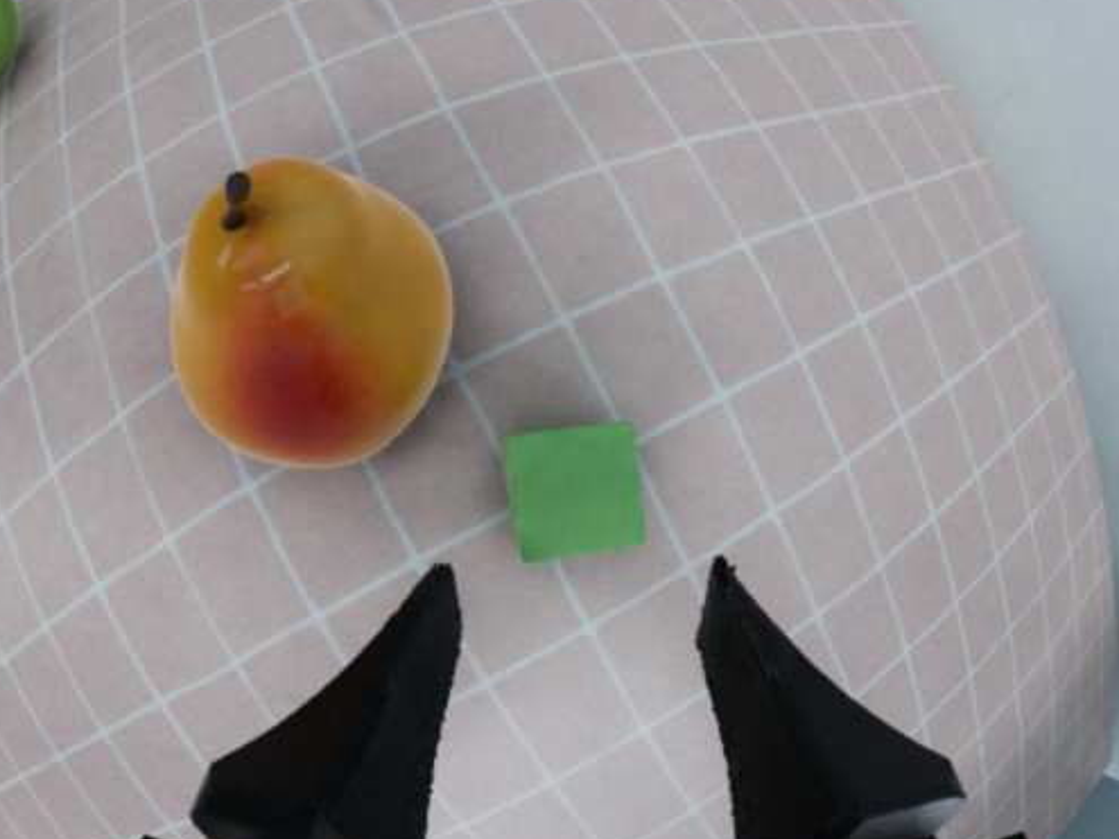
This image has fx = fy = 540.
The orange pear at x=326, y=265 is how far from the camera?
87 millimetres
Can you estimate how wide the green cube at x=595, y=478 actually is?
37 millimetres
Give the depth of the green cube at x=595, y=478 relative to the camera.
142 millimetres
